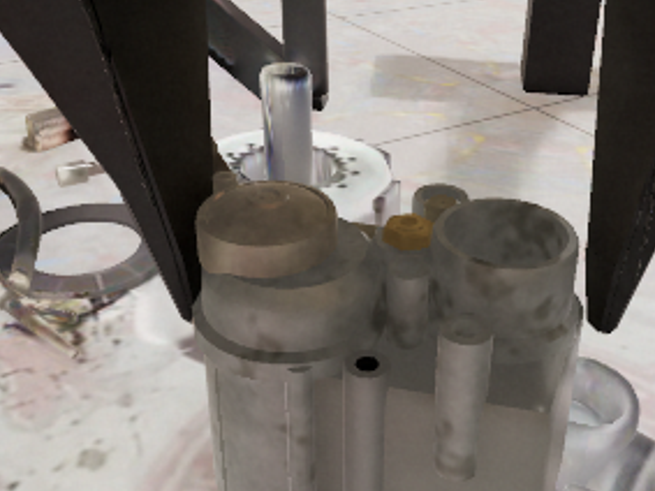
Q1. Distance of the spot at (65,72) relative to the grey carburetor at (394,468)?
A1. about 8.8cm

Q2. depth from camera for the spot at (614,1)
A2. about 15.4cm

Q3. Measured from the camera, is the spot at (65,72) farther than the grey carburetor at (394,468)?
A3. no

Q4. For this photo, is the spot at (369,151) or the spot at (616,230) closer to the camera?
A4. the spot at (616,230)

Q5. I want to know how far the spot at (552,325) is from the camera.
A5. about 14.9cm

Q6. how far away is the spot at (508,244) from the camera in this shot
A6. about 16.6cm

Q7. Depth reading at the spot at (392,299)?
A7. about 15.1cm

